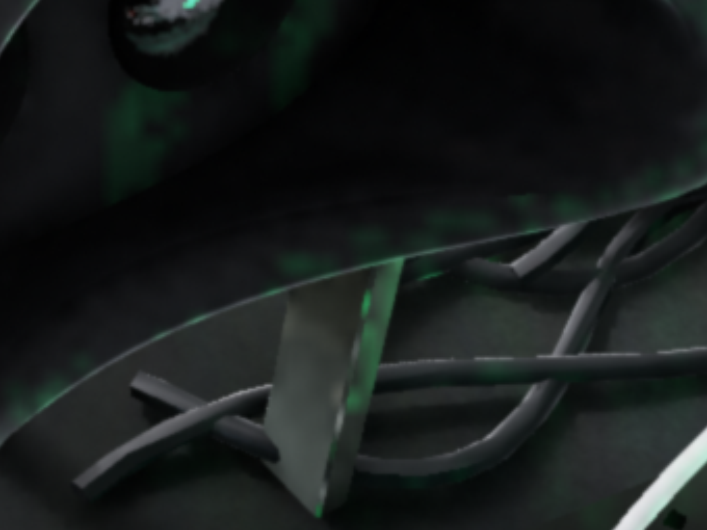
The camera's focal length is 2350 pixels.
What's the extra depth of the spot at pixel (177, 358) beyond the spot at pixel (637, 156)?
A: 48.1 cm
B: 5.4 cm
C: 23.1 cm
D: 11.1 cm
D: 11.1 cm
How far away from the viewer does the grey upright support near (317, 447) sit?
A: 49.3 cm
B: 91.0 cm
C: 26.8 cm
A: 49.3 cm
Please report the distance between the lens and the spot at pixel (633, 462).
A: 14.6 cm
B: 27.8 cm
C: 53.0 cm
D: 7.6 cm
C: 53.0 cm
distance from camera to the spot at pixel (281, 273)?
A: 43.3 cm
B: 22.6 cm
A: 43.3 cm
